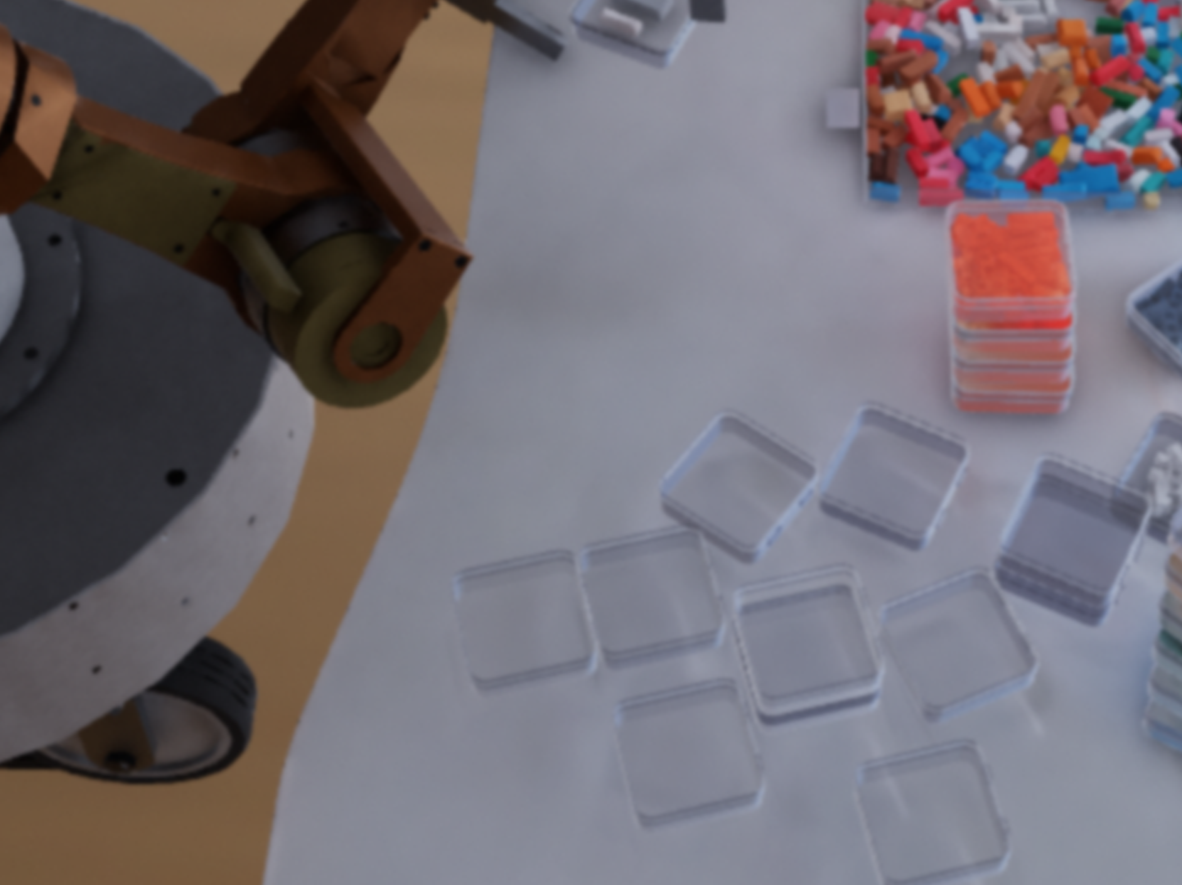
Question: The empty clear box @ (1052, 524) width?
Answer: around 5.6 cm

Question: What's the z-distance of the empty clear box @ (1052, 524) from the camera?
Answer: around 119.4 cm

